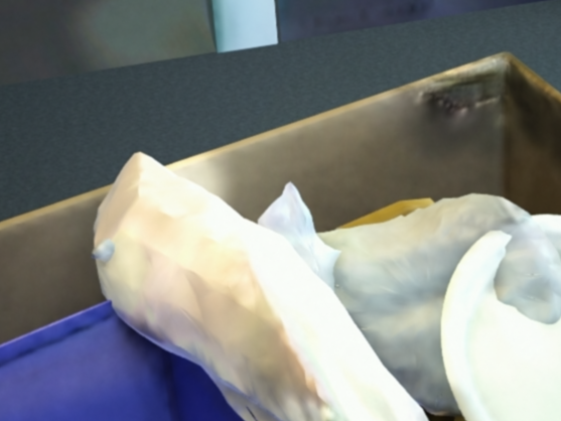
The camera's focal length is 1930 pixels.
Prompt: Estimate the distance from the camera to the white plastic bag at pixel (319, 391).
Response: 93.6 cm.

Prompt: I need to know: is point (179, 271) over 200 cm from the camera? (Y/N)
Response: N.

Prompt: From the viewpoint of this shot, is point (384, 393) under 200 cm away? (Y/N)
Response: Y.

